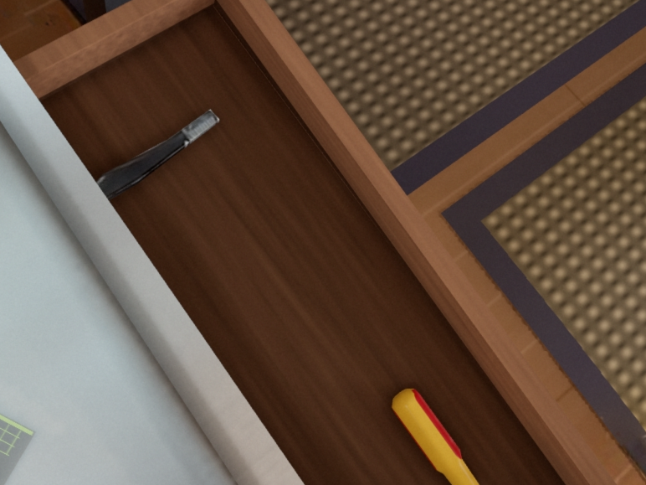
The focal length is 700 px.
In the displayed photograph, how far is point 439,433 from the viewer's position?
0.363m

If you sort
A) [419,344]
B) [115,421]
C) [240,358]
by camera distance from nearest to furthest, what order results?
[115,421] → [240,358] → [419,344]

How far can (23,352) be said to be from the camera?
269mm

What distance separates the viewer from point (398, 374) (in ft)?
1.247

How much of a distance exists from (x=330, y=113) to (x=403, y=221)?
0.230 ft

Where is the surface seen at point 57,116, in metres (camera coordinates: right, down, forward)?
(-0.143, -0.068, 0.370)

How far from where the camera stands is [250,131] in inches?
15.47

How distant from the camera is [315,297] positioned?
0.379m

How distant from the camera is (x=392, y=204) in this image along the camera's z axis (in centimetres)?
37.0

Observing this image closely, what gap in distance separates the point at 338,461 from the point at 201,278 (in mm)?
119

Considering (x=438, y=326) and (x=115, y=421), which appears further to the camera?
(x=438, y=326)

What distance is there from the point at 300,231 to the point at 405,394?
0.339 feet

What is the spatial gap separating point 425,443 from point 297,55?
0.709ft

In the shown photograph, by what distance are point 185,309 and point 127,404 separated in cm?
9.4

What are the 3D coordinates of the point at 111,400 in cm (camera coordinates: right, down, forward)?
(-8.3, 6.2, 27.2)

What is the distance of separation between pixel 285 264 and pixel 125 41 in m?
0.149

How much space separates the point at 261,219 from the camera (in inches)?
15.06

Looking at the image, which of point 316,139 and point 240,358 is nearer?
point 240,358

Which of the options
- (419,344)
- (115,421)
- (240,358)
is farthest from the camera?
(419,344)

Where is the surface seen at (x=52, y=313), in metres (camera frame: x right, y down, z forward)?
(-0.108, 0.028, 0.274)

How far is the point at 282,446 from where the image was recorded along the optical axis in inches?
14.08

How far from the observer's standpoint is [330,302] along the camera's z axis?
0.381 m
